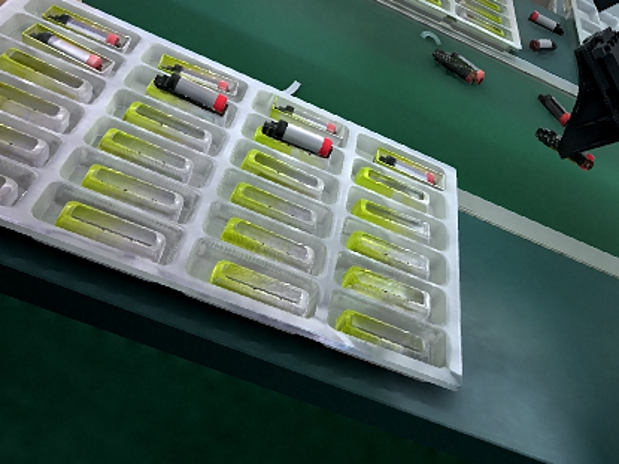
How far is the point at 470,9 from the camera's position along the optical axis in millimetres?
1282

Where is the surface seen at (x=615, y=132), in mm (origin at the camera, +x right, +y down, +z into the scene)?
(304, -99, 797)

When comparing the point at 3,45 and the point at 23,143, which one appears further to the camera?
the point at 3,45

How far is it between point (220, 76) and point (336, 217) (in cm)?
20.6

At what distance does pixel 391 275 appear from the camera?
0.708m

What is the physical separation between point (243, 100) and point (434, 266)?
246 mm

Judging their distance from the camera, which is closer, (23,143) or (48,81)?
(23,143)

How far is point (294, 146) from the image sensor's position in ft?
2.660

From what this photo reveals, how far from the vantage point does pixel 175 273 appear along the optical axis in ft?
1.986

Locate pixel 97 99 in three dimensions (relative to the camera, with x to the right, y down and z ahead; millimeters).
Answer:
(-178, -113, 722)

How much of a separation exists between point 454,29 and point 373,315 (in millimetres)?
707

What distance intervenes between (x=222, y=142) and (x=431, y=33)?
548 millimetres

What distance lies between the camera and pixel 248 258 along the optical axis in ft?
2.138

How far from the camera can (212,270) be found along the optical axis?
2.112ft

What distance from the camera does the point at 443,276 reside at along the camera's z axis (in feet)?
2.395

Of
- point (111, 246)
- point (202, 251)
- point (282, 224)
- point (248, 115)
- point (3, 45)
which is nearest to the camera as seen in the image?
point (111, 246)

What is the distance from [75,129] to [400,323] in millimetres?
303

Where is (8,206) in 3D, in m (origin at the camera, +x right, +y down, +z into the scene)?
(-0.212, -0.018, 0.613)

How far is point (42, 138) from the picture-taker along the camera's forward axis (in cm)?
66.8

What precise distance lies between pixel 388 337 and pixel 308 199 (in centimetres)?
14.7

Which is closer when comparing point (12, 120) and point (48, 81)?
point (12, 120)

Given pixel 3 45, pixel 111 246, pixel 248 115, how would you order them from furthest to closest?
pixel 248 115 → pixel 3 45 → pixel 111 246

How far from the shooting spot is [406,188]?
2.703 feet
